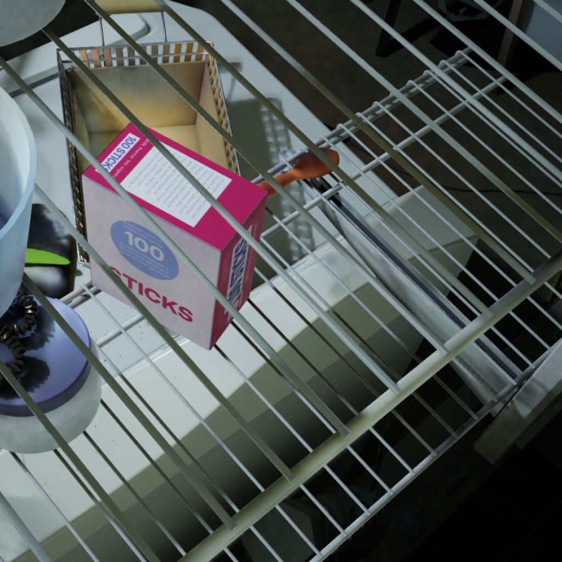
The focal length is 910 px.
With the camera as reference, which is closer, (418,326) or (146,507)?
(418,326)

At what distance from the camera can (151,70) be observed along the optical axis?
3.936 feet

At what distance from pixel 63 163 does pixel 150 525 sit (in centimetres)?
48.0

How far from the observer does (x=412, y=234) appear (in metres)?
1.05

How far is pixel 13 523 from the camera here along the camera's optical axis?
0.28 meters

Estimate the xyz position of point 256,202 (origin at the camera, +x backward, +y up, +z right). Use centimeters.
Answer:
(-64.6, 5.6, -1.7)

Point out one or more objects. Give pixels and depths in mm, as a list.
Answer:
- green utensil [31,257]: 1099 mm

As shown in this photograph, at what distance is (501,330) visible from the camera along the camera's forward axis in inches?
87.58

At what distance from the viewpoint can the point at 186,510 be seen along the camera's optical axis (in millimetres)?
1192

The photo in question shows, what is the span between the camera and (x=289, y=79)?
2.56 meters

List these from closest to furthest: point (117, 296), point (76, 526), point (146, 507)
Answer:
point (146, 507) → point (117, 296) → point (76, 526)

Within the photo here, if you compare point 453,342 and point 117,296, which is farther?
point 117,296

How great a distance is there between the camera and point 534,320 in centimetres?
225.1

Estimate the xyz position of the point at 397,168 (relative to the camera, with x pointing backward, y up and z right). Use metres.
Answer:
(-2.435, 0.300, 0.310)

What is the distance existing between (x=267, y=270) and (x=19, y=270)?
0.85 m

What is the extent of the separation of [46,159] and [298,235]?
34.8 centimetres

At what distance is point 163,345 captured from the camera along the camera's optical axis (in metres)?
1.08

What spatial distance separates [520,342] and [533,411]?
57.41 inches
